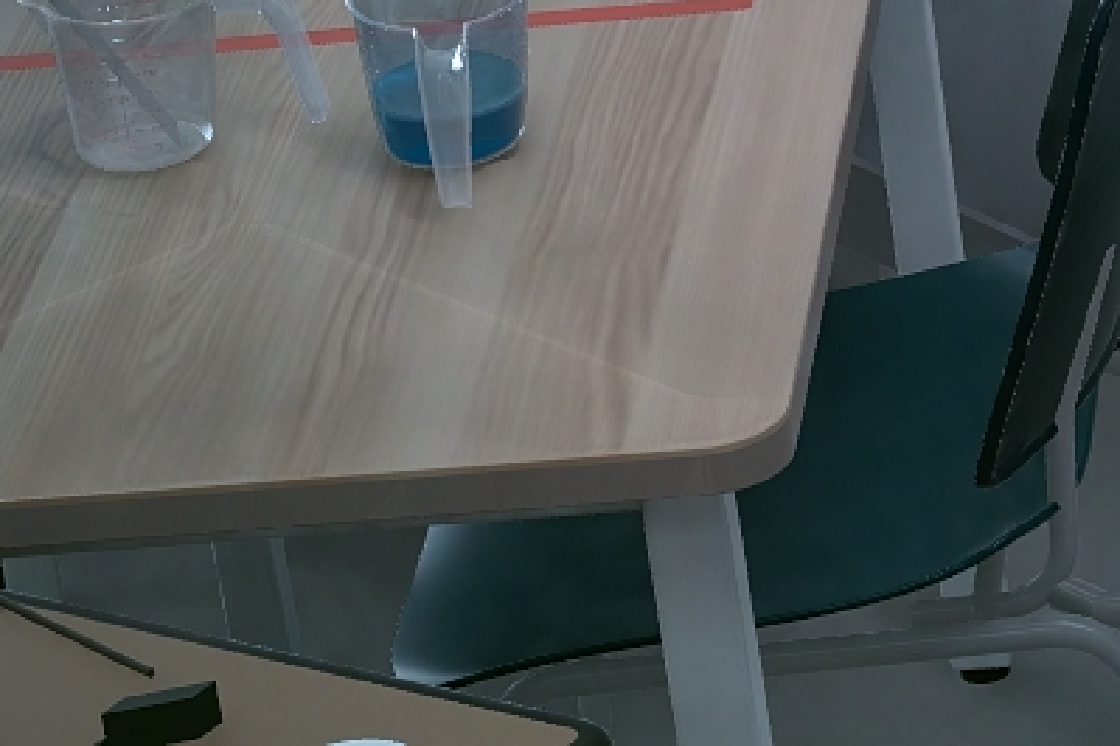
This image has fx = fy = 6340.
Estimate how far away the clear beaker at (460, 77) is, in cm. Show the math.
Physical size ~ 8.2 cm
Edges: (365, 75), (527, 79)
Size in pixels = sqrt((527 - 365)**2 + (79 - 75)**2) = 162 px
Distance = focal length * physical size / size in pixels = 6340 * 8.2 / 162 = 320.9 cm
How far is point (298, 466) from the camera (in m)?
2.940
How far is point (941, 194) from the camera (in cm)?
406.7
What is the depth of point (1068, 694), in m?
4.190
